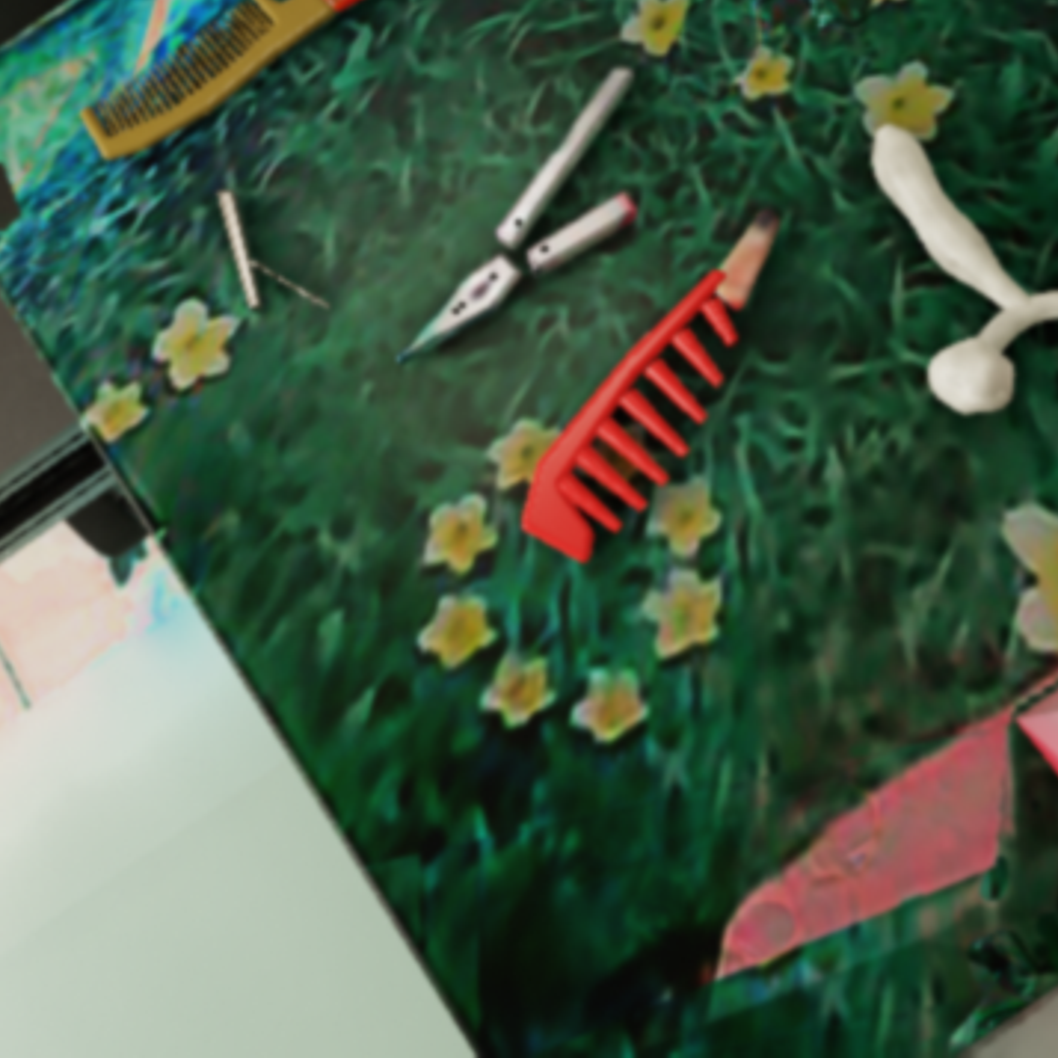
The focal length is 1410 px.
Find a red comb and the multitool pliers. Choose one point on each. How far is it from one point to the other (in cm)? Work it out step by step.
Red comb: at (546, 490), depth ≈ 59.2 cm
Multitool pliers: at (552, 167), depth ≈ 61.9 cm
Difference across the image ≈ 14.2 cm
Depth difference = 61.9 − 59.2 = 2.7 cm
Straight-line distance = √(difference across the image² + depth difference²) = √(14.2² + 2.7²) = 14.5 cm
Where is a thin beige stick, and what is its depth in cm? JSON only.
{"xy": [244, 274], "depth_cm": 63.5}
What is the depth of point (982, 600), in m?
0.564
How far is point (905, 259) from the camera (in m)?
0.599
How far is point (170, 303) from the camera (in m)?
0.646
